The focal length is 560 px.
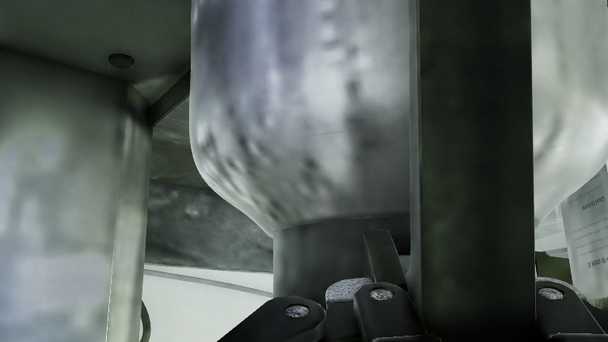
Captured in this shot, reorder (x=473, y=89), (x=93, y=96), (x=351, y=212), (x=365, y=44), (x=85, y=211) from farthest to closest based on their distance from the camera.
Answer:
(x=93, y=96) → (x=85, y=211) → (x=351, y=212) → (x=365, y=44) → (x=473, y=89)

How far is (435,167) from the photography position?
109 mm

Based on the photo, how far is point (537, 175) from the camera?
171 mm

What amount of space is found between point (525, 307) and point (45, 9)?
0.328m

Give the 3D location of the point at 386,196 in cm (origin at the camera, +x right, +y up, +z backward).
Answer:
(2.5, -0.8, -16.8)

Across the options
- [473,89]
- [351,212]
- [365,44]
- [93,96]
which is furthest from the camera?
[93,96]

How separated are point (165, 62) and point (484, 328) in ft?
1.109

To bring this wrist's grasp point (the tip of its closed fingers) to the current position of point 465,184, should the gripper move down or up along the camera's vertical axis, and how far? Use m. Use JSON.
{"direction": "up", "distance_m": 0.024}

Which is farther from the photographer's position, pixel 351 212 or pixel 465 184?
pixel 351 212

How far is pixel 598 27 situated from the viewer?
17.5 centimetres

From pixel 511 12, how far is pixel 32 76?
35.7cm

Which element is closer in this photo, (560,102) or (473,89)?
(473,89)

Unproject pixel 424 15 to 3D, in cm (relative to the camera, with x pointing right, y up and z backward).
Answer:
(2.4, 3.0, -10.9)

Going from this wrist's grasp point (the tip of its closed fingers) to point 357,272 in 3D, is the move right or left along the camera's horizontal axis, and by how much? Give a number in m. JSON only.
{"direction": "left", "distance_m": 0.019}

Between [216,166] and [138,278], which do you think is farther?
[138,278]

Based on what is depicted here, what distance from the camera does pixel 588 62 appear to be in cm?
16.5

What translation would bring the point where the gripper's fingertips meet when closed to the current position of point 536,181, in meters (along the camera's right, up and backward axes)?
(0.036, 0.023, -0.008)

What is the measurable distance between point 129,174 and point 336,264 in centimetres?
27.7

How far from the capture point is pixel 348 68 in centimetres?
15.2

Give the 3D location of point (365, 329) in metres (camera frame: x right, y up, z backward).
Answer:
(0.012, -0.031, -0.107)

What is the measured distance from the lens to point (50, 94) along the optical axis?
1.269 feet

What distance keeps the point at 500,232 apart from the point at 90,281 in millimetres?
322

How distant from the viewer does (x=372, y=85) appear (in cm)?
15.1

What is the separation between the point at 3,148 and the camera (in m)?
0.360

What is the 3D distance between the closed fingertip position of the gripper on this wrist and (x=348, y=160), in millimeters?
37

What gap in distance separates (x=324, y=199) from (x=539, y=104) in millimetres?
68

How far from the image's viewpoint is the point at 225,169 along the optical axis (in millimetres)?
189
